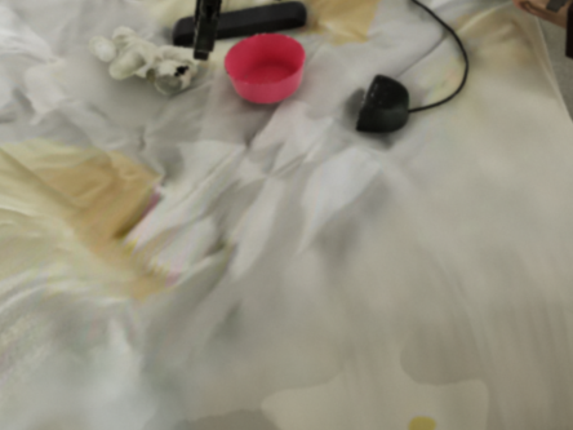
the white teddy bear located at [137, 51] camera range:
2.83 meters
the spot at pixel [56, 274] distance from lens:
2.59 meters
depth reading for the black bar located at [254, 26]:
2.93 meters
